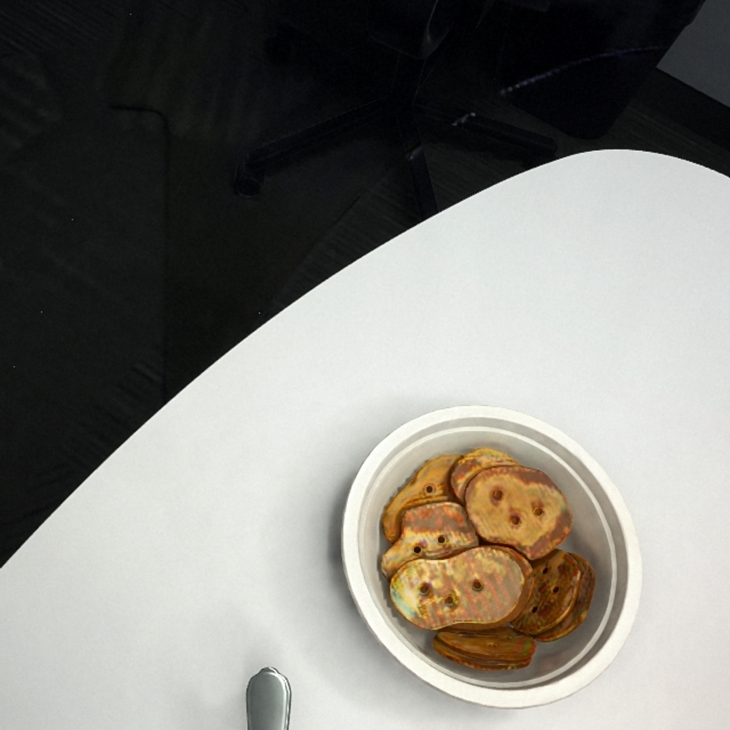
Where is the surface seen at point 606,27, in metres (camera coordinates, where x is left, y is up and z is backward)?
(-0.474, 0.662, -1.492)

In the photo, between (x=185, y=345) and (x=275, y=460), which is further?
(x=185, y=345)

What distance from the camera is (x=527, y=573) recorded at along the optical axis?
0.403m

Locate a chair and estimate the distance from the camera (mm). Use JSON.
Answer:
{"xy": [422, 37], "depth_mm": 1206}

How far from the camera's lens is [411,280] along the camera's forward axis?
1.733ft

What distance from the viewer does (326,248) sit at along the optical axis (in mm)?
1486

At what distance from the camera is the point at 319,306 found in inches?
19.94

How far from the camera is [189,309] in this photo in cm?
137.2

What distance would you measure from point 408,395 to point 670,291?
22.2cm

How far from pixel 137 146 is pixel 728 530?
1.377 meters

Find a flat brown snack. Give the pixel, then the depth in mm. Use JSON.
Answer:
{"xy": [426, 521], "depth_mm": 414}

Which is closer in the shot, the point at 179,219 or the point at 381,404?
the point at 381,404

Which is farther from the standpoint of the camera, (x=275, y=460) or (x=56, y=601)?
(x=275, y=460)

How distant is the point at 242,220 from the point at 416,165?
0.356 meters

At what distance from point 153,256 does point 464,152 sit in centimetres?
71.5

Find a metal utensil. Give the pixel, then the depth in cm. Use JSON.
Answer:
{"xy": [274, 695], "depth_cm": 32.7}

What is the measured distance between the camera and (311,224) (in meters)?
1.509

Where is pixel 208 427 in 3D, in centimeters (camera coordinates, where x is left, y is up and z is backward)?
(9.4, -3.7, -45.3)

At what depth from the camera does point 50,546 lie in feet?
1.336

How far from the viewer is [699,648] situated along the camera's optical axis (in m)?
0.432
